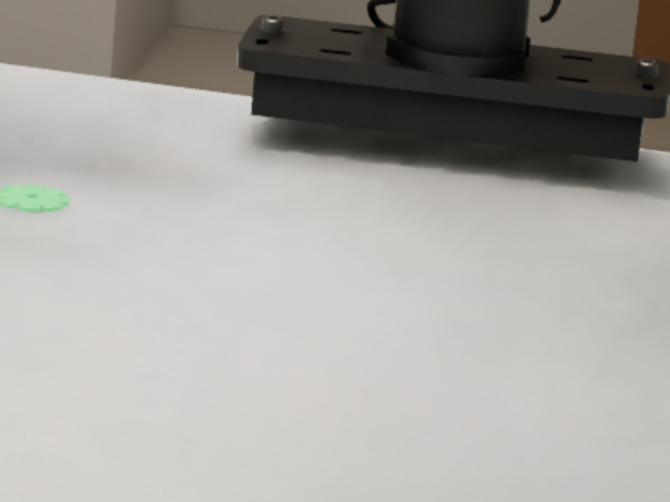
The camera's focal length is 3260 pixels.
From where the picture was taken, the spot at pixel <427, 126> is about 1.51 meters away.
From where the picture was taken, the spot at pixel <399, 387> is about 1.24 meters away.
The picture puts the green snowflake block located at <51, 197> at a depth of 1.42 meters.
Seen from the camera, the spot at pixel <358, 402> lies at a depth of 1.22 meters.
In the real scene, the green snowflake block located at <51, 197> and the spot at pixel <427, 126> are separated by 0.19 meters, point to point.
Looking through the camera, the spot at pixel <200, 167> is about 1.49 meters away.
